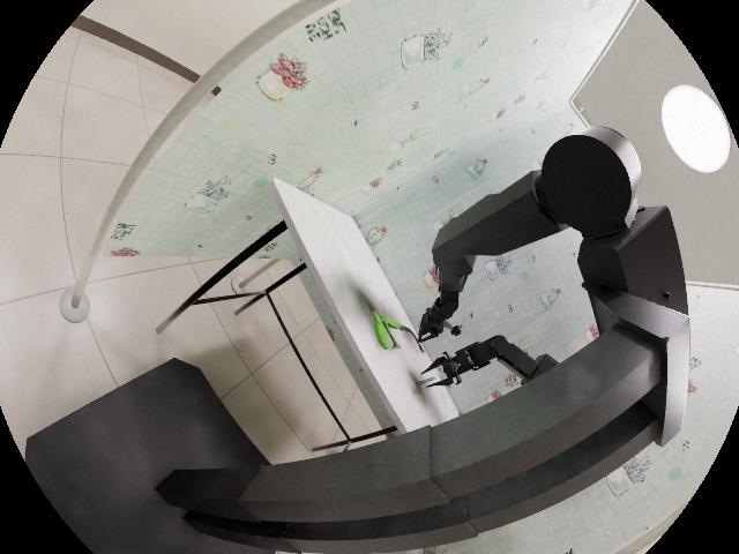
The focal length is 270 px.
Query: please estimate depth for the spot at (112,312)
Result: The z-distance from the camera to the spot at (112,312) is 61.8 cm.
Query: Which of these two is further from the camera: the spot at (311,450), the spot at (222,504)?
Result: Comparing how far the spot at (311,450) and the spot at (222,504) are from the camera, the farther is the spot at (311,450).
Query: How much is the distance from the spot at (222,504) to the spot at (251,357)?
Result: The distance from the spot at (222,504) to the spot at (251,357) is 99.2 cm.
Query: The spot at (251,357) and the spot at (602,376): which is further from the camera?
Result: Depth comparison of the spot at (251,357) and the spot at (602,376): the farther is the spot at (251,357).
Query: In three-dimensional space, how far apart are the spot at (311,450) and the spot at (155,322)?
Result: The vector from the spot at (311,450) to the spot at (155,322) has a length of 94.6 cm.
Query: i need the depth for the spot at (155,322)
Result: Along the camera's viewing axis, the spot at (155,322) is 77.9 cm out.
